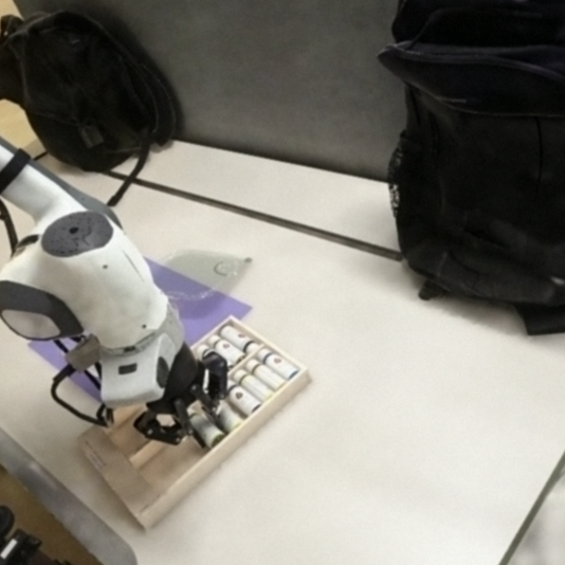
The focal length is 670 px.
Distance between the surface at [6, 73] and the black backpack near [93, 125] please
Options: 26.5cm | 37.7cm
26.5cm
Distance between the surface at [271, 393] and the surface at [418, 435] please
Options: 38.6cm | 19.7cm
19.7cm
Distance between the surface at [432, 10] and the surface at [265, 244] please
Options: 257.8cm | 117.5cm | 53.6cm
53.6cm
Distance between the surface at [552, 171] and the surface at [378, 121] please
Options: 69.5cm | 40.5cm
40.5cm
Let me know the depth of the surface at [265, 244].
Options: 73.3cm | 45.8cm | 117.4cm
117.4cm
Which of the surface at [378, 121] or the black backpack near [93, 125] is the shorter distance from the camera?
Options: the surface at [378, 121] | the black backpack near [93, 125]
the surface at [378, 121]
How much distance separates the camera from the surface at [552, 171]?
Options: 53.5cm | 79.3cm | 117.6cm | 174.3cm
79.3cm
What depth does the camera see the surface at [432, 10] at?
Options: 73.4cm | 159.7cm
73.4cm
